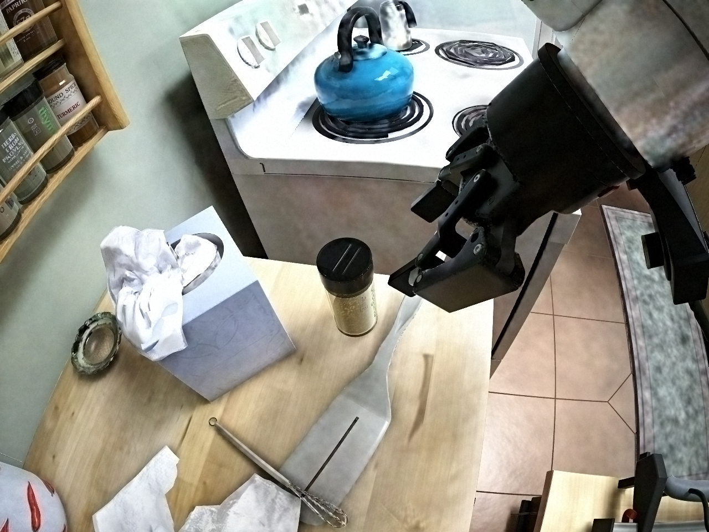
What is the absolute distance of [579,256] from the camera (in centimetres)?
151.4

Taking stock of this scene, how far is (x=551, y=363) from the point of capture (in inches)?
48.58

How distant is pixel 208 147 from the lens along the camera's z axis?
68.7 cm

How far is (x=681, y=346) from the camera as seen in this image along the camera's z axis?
3.724 feet

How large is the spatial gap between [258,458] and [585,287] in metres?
1.58

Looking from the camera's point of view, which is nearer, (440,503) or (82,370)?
(440,503)

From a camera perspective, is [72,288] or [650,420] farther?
[650,420]

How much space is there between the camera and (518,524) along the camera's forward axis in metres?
0.83

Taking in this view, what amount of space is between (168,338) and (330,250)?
0.16 meters

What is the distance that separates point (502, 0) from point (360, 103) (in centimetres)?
79.4

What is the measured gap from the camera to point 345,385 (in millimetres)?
352

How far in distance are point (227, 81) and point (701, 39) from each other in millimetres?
561

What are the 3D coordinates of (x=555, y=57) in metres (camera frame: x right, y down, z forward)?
(0.088, -0.091, 0.125)

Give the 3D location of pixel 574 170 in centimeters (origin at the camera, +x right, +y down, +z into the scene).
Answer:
(9.4, -4.0, 13.3)

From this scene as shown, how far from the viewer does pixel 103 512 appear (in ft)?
0.82

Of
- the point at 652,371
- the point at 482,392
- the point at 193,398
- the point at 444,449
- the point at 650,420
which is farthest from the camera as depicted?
the point at 652,371

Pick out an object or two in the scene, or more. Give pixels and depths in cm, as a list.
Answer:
- white tissue [152,251]: 28.1 cm
- small dish [92,334]: 40.0 cm
- gray slotted spatula [357,401]: 33.8 cm
- light blue tissue box [200,245]: 29.8 cm
- small whisk [231,438]: 31.9 cm
- spice jar [348,312]: 34.1 cm

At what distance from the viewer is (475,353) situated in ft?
1.17
